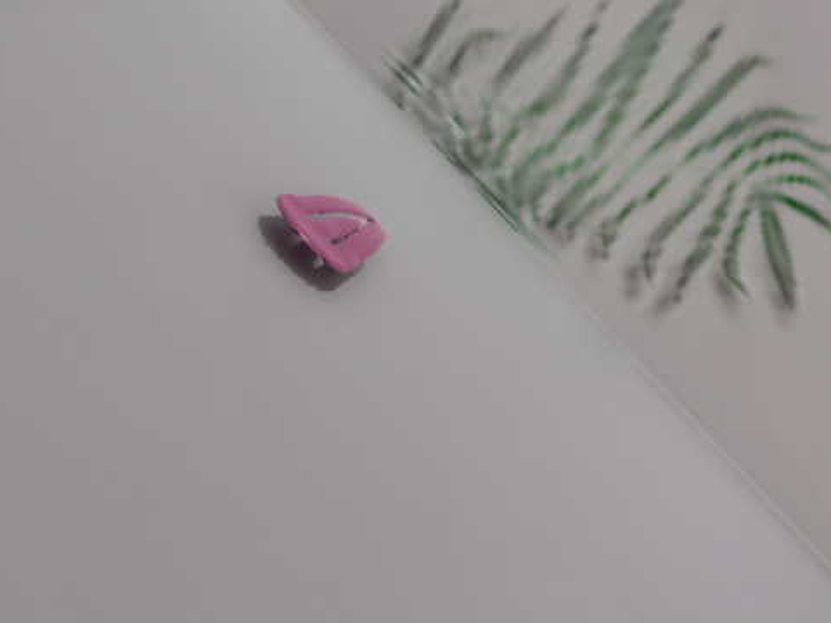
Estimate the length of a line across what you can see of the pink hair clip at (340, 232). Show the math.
True size ≈ 1.2 cm
Endpoints: (303, 195), (366, 258)
Apparent size = √((366 - 303)² + (258 - 195)²) = 89 px
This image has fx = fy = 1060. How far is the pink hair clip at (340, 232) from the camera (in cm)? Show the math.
Distance from the camera = focal length × true size / apparent size = 1060 × 1.2 / 89 = 14.3 cm
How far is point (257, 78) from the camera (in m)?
0.193
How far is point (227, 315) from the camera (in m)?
0.104
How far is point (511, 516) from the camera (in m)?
0.125
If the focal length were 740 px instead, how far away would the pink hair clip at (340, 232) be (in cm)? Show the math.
Distance from the camera = focal length × true size / apparent size = 740 × 1.2 / 89 = 10.0 cm
